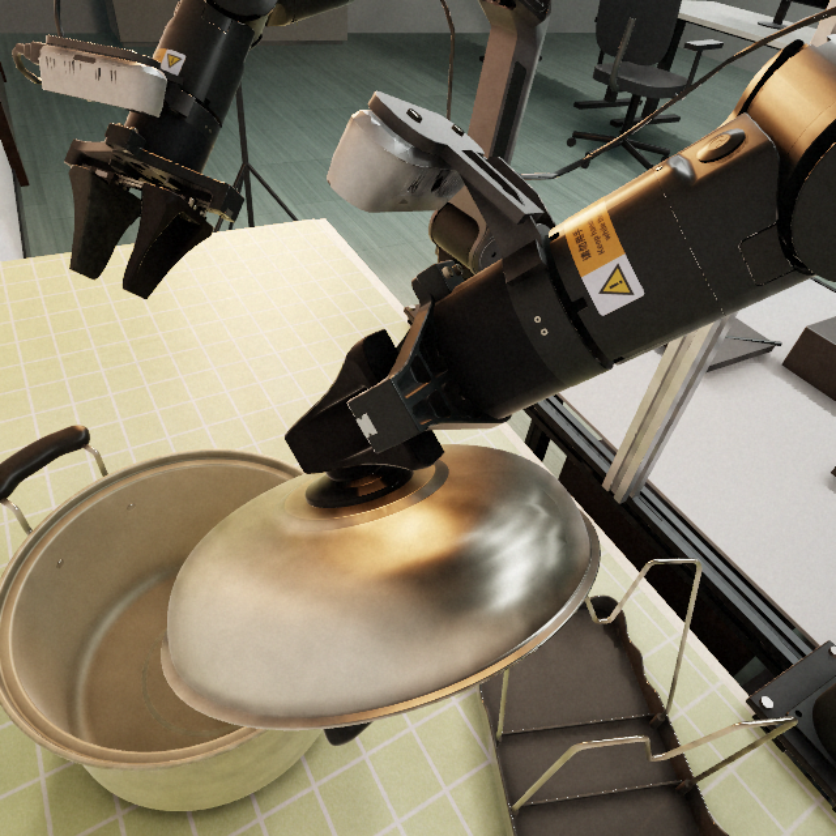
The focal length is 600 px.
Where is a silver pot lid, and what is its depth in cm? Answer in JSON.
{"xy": [315, 551], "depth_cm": 24.0}
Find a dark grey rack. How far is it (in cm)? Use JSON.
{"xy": [584, 728], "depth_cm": 46.0}
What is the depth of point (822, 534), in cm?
65.4
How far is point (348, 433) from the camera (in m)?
0.255
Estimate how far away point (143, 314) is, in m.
0.799
